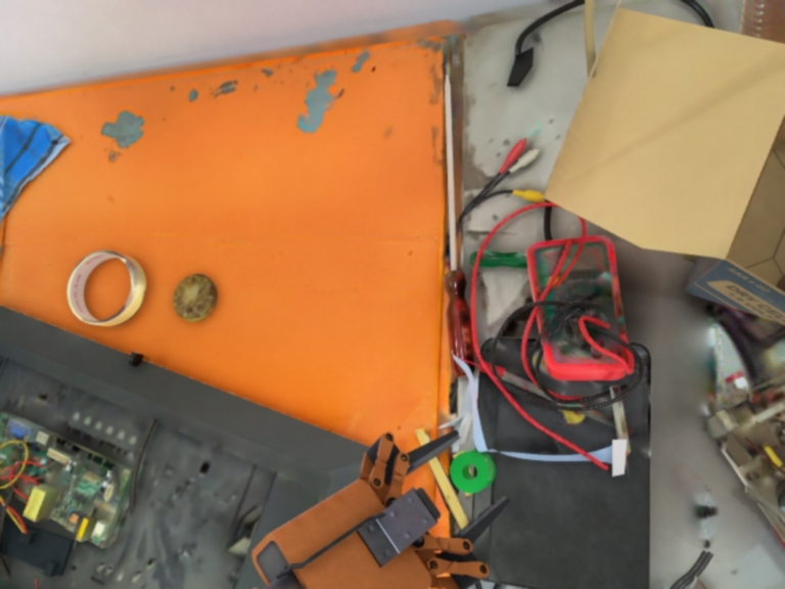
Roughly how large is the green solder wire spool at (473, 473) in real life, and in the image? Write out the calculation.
True span ≈ 3.3 cm
Endpoints: (466, 452), (479, 491)
Span in pixels = √((479 - 466)² + (491 - 452)²) = 41 px
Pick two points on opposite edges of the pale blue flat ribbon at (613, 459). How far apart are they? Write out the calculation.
True span ≈ 2.4 cm
Endpoints: (607, 447), (622, 474)
Span in pixels = √((622 - 607)² + (474 - 447)²) = 31 px
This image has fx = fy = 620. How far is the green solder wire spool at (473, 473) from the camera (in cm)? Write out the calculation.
Depth = focal length · true span / span in pixels = 620 · 3.3 / 41 = 49.9 cm
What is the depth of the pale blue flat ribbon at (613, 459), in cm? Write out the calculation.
Depth = focal length · true span / span in pixels = 620 · 2.4 / 31 = 48.0 cm
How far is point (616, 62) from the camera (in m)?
0.466
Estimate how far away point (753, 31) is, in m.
0.545
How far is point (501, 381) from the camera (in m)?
0.536
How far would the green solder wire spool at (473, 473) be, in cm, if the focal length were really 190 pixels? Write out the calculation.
Depth = focal length · true span / span in pixels = 190 · 3.3 / 41 = 15.3 cm
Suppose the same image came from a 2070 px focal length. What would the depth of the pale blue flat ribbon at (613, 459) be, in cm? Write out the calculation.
Depth = focal length · true span / span in pixels = 2070 · 2.4 / 31 = 160.3 cm
